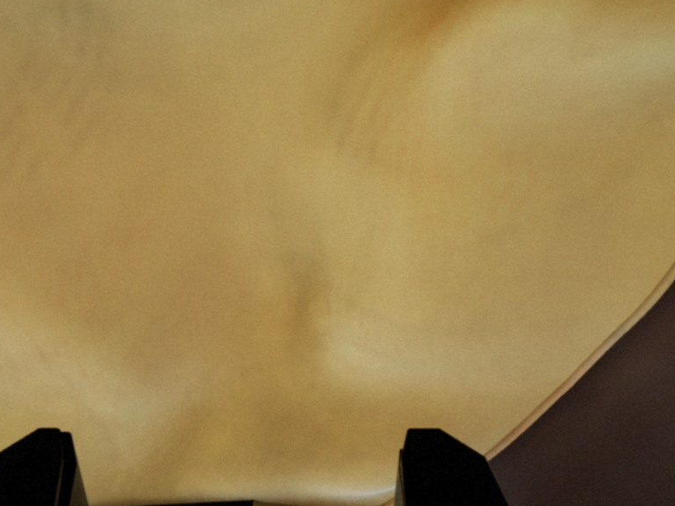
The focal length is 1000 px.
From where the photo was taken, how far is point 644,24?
14.1 centimetres

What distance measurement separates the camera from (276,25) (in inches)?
6.63

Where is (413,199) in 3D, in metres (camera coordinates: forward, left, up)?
(0.168, -0.013, 0.009)

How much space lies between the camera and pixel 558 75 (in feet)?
0.496

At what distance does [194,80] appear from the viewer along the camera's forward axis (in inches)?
6.86

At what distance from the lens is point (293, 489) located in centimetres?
22.1

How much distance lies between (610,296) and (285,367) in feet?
0.223

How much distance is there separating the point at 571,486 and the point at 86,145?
0.147 m

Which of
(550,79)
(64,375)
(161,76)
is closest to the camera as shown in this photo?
(550,79)

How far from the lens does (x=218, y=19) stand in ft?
0.546

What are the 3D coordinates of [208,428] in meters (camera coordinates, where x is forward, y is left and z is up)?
(0.219, 0.028, -0.039)

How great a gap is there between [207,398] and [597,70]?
11.0 cm

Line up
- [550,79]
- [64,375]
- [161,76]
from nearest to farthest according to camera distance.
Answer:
[550,79] < [161,76] < [64,375]

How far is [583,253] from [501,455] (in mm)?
79

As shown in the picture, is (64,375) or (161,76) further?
(64,375)

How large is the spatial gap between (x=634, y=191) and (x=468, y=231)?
0.099ft

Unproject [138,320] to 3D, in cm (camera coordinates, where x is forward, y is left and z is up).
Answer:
(19.0, 3.8, -1.3)

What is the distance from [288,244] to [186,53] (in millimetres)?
45

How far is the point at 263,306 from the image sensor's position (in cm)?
20.7

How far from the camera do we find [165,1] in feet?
0.530

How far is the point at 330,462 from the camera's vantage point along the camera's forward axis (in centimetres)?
21.3

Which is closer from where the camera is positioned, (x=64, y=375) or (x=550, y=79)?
(x=550, y=79)
